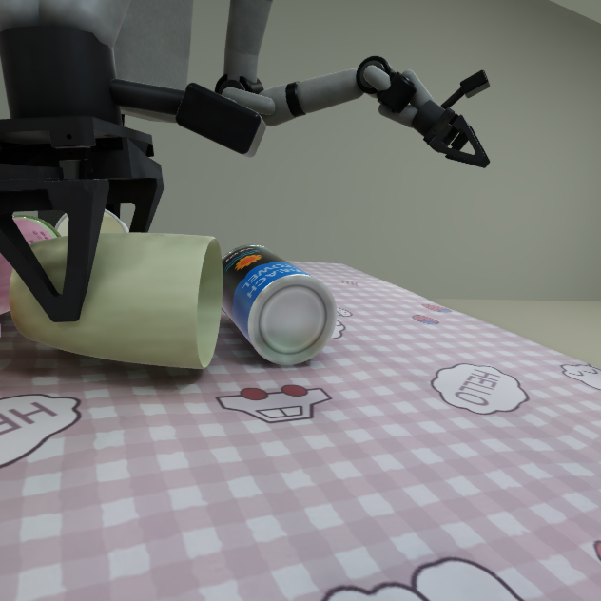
the point at (211,238) depth estimate: 0.284 m
depth reading for the point at (40,177): 0.220 m
3D dist the point at (92,258) to the point at (93,164): 0.056 m
the point at (92,258) depth from viewpoint: 0.249 m
